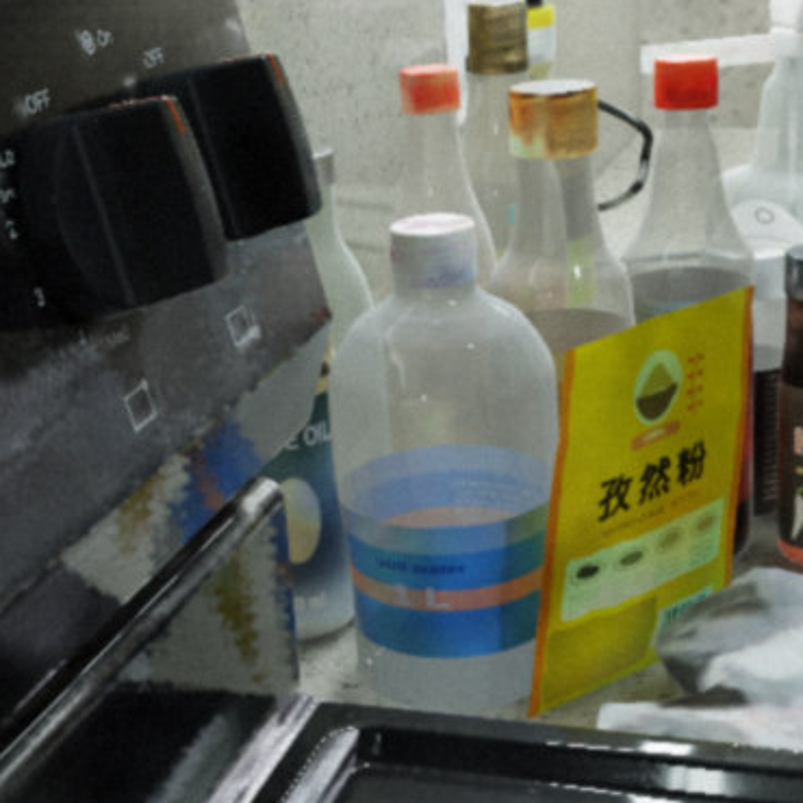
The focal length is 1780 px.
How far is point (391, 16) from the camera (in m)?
1.10
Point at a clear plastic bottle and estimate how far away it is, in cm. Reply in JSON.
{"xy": [439, 580], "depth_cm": 72.8}
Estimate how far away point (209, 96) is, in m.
0.51
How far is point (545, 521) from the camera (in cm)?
74.1
